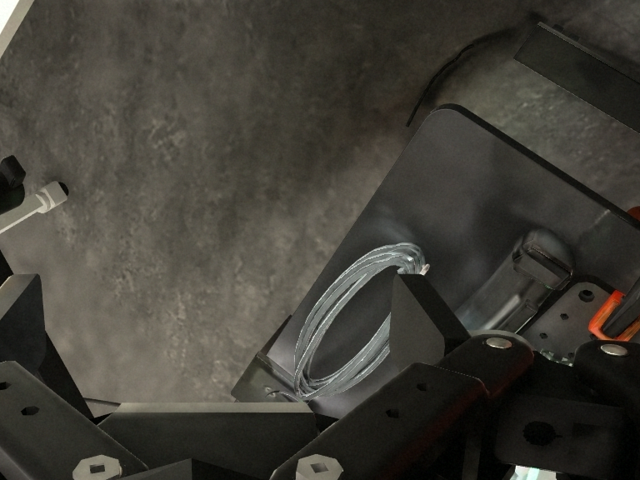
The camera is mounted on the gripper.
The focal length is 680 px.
lateral correction for the surface at column 502, row 260: Right
the surface at column 627, row 272 left/right of gripper: Right
gripper advance to level with the surface at column 627, row 272: 31 cm
